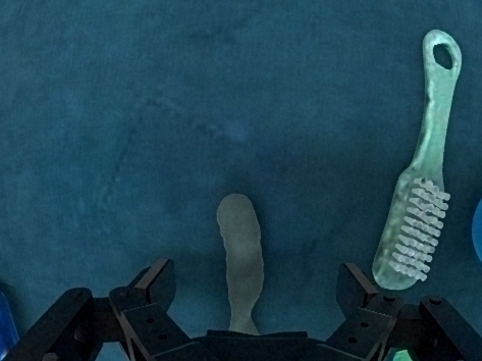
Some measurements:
the mint green brush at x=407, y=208 less than 18 centimetres from the end effector fingertips
True or false?
True.

how far should the hand go to the side and up or down to be in front of the spot at x=378, y=272
Use cm. A rough figure will do.
Right 7 centimetres / down 1 centimetre.

